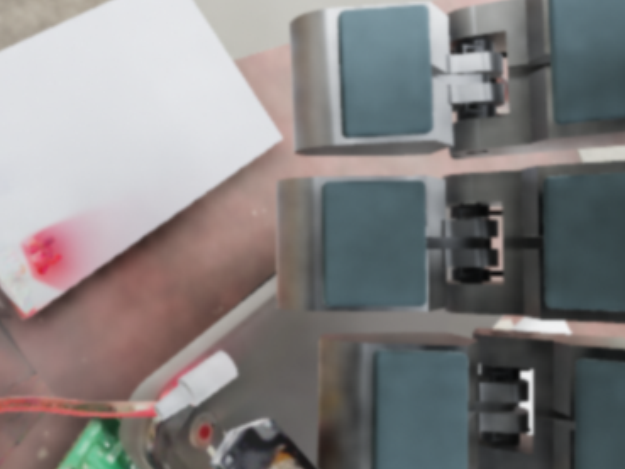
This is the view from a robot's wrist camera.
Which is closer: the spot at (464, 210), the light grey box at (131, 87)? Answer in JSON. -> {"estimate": "spot at (464, 210)"}
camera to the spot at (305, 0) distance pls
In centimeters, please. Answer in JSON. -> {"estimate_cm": 91.4}
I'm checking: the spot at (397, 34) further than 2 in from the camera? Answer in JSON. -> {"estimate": true}
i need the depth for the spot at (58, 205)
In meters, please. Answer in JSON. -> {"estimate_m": 0.207}
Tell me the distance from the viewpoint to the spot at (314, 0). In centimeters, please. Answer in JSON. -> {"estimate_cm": 90.4}
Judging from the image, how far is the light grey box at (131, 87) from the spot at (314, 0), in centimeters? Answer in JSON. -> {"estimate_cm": 73.2}
